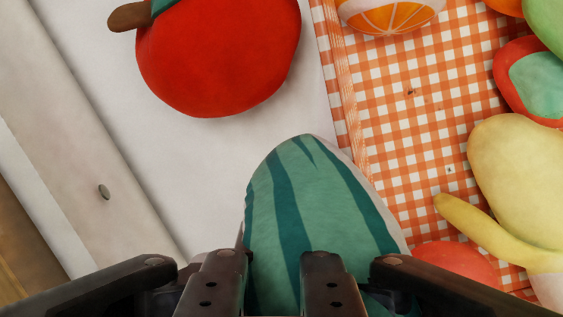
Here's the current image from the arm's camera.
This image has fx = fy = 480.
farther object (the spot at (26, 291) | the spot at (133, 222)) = spot at (133, 222)
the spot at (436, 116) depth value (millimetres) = 279
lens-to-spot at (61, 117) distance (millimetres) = 233
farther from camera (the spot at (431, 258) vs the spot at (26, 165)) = spot at (431, 258)
